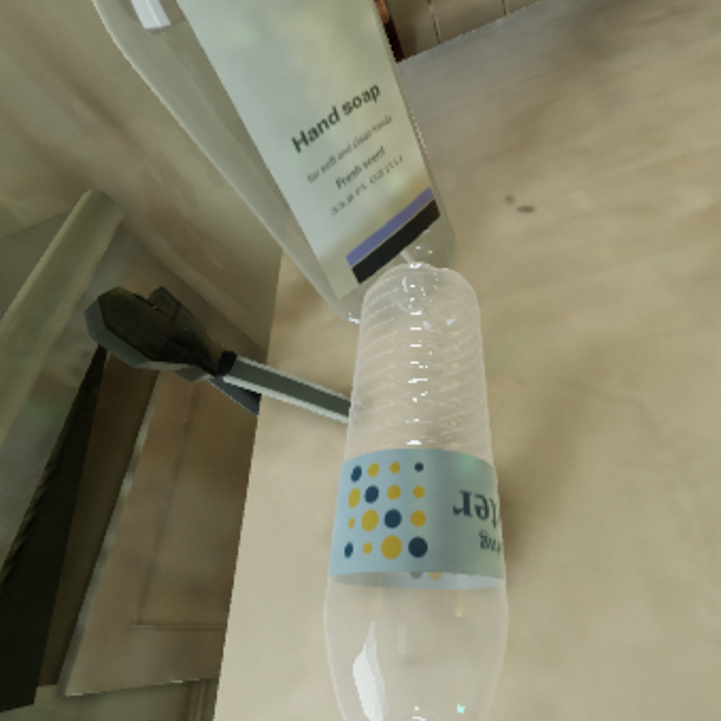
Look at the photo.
What is the forward (approach-axis) distance from the jaw tips to the soap dispenser bottle near column 324, row 111? Answer in inches. Roughly is fine.
4

How long is a straight line from the fingertips to pixel column 605, row 49? Answer in inches. Roughly is fine.
17

From the hand camera, give the soap dispenser bottle near column 324, row 111's vertical offset from the gripper centerline. Answer in inches. Roughly is fine.
up: 6

Which way should I jog the tool to line it up with the soap dispenser bottle near column 324, row 111, left or right?
left

